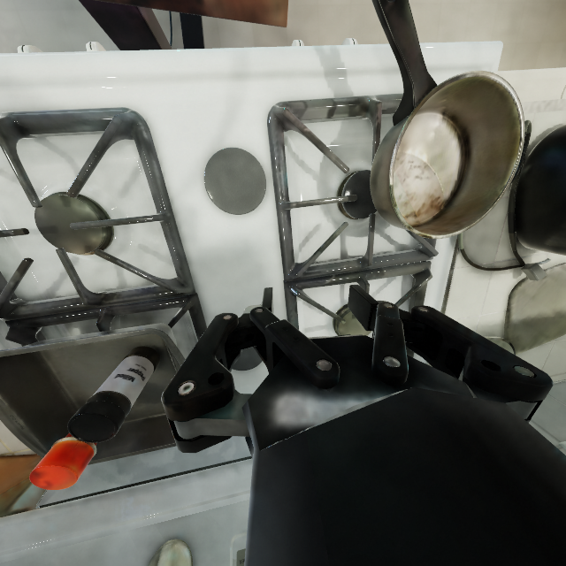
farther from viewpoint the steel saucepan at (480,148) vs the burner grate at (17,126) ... steel saucepan
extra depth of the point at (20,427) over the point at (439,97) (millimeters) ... 45
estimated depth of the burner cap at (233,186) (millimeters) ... 258
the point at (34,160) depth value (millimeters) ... 246
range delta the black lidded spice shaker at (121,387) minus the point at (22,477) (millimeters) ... -93
